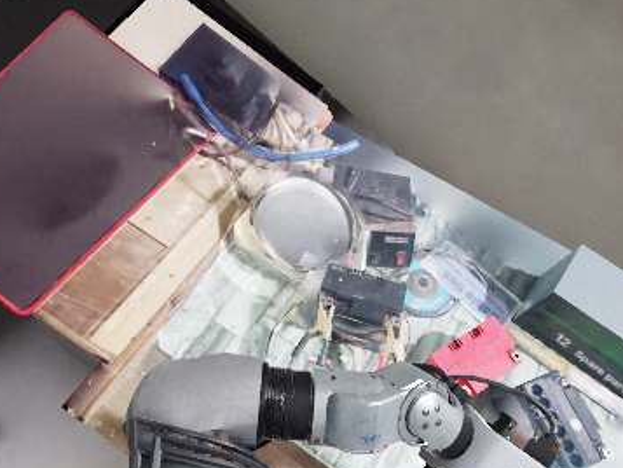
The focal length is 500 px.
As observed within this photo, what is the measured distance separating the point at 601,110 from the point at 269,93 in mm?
873

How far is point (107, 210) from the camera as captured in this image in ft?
2.37

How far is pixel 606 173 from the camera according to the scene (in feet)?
4.45

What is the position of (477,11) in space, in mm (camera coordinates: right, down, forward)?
(430, -580, 1387)

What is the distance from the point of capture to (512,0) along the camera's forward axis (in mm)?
1306

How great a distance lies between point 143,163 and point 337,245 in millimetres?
326

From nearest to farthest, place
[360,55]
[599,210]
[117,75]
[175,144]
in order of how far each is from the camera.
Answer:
[175,144]
[117,75]
[599,210]
[360,55]

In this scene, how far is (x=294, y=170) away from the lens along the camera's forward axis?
0.86 metres

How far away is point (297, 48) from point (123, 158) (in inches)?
55.19

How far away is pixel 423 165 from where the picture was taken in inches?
72.50

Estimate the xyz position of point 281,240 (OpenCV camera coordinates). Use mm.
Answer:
(-46, 10, 753)

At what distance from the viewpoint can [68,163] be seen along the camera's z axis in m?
0.76

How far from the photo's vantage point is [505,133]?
151.9 cm

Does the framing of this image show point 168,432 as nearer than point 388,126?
Yes

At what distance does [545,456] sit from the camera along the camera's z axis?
401mm

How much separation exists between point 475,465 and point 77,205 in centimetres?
61.7

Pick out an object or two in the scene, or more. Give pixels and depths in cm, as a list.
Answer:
- printed plastic packet [463, 278]: 80.8 cm
- large grey box [587, 325]: 70.0 cm
- round steel tray [288, 224]: 76.9 cm

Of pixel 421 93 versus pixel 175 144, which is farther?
pixel 421 93
